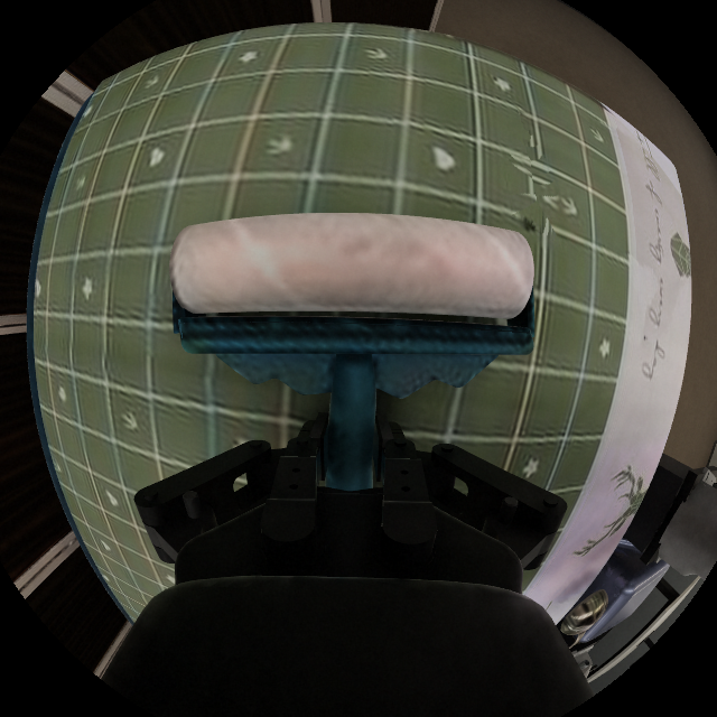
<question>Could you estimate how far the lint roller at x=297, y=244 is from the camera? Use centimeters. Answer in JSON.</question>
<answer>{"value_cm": 10.0}</answer>
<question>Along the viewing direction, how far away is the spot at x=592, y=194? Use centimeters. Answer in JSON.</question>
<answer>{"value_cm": 13.9}</answer>
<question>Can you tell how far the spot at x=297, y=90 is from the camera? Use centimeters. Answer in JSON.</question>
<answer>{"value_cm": 12.7}</answer>
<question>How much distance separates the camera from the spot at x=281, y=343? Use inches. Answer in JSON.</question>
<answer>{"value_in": 4.5}</answer>
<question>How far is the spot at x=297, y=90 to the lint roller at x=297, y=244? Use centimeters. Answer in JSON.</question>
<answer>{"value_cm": 14.1}</answer>
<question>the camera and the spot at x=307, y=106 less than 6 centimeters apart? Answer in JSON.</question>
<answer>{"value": false}</answer>
